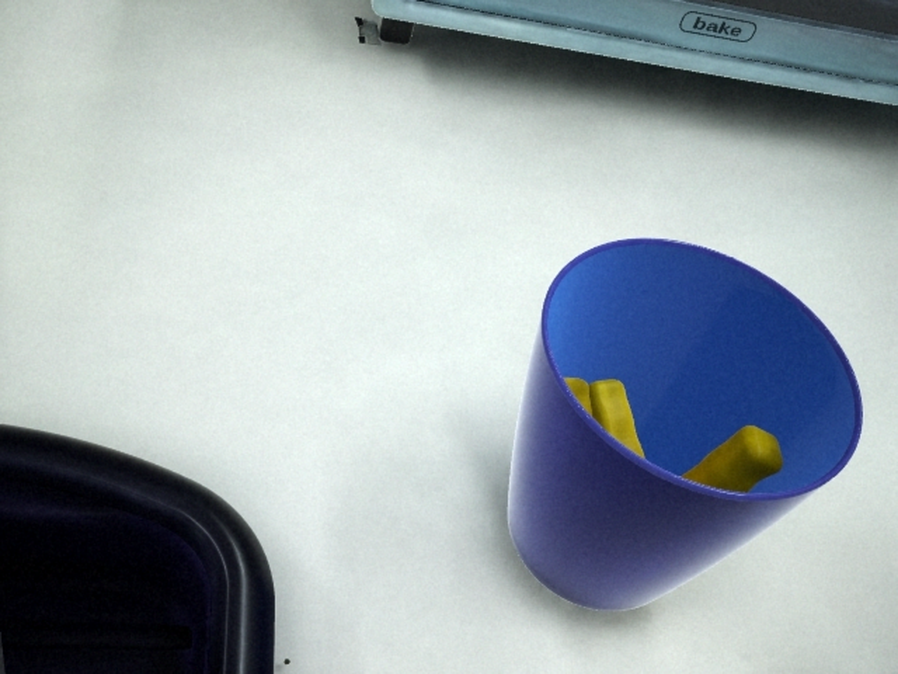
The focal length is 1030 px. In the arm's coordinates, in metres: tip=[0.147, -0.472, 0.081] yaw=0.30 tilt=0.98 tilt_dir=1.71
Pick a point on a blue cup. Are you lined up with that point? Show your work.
Blue cup: pixel (585, 534)
Where the gripper would land if lowered straight down: below the image
Gap right in the image: about 0.055 m
Gap up in the image: about 0.073 m
Image right, in the arm's axes = (cos(yaw), sin(yaw)) = (cos(0.30), sin(0.30)) = (0.955, 0.296)
Image up, in the arm's axes = (-sin(yaw), cos(yaw)) = (-0.296, 0.955)
Move = gap right * image right + gap up * image up = 0.055 * (0.955, 0.296) + 0.073 * (-0.296, 0.955) = (0.031, 0.086) m
Goal = tip + move = (0.147, -0.472) + (0.031, 0.086) = (0.178, -0.386) m
Length of the move = sqrt(0.031^2 + 0.086^2) = 0.091 m
Lined up (within 0.02 m)? 0.091 >= 0.02, so no
